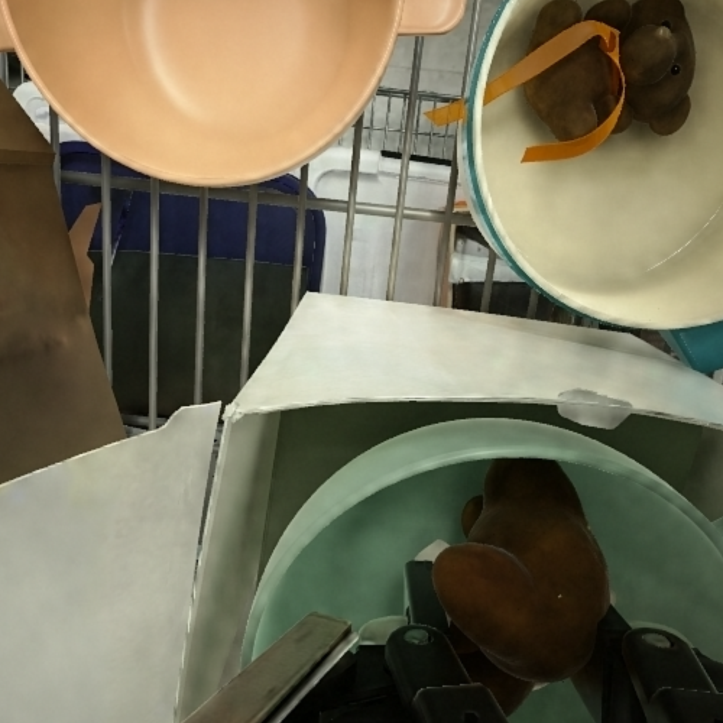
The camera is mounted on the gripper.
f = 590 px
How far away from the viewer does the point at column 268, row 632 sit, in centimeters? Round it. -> That's 15 cm.
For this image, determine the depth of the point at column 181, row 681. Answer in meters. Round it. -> Somewhere near 0.13 m.
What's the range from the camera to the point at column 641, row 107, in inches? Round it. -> The camera is 8 in from the point at column 641, row 107.
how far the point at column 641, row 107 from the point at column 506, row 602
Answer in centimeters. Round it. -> 18 cm or so.
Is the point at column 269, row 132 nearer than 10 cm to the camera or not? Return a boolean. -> False
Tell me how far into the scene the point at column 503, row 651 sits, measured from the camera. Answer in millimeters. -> I'd estimate 118 mm.
